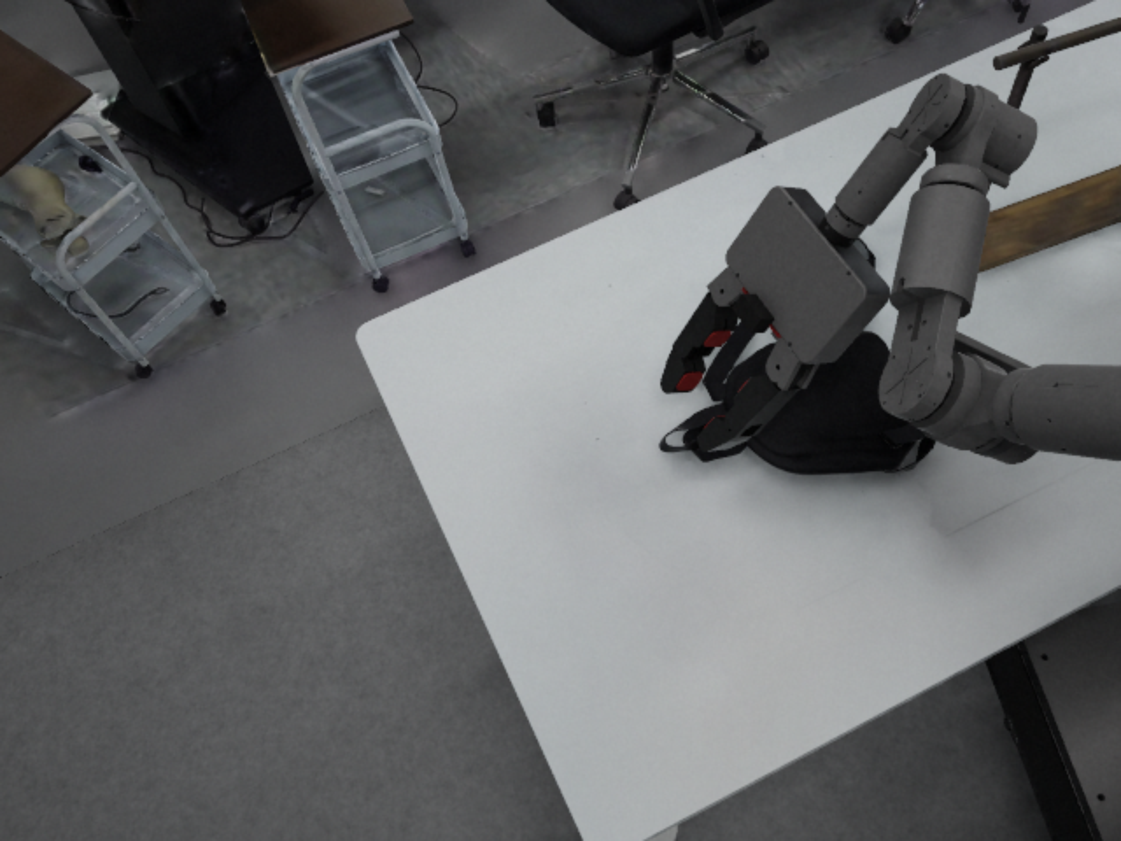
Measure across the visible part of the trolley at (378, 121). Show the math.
True size ≈ 27.8 cm
Edges: (308, 148), (425, 103)
Size in pixels = √((425 - 308)² + (148 - 103)²) = 125 px
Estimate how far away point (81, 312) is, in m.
2.407
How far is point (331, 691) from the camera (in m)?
1.976
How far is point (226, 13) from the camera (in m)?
2.544
